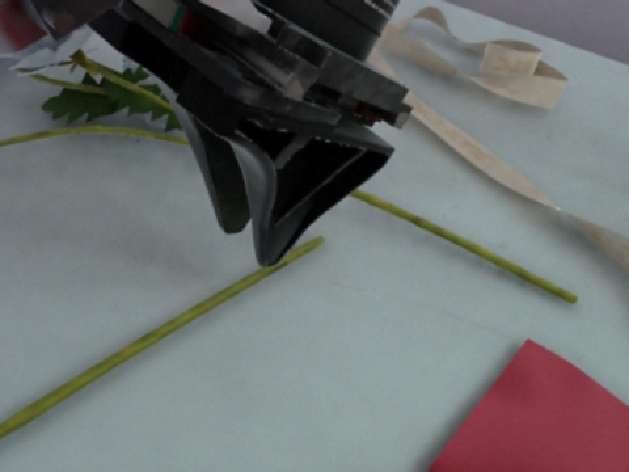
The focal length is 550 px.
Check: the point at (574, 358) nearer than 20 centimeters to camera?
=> Nope
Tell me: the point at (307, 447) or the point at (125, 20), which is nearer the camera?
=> The point at (125, 20)
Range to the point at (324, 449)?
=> 23 centimeters
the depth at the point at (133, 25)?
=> 17 centimeters
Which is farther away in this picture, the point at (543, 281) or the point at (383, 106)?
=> The point at (543, 281)
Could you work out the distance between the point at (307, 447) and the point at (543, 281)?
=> 17 centimeters
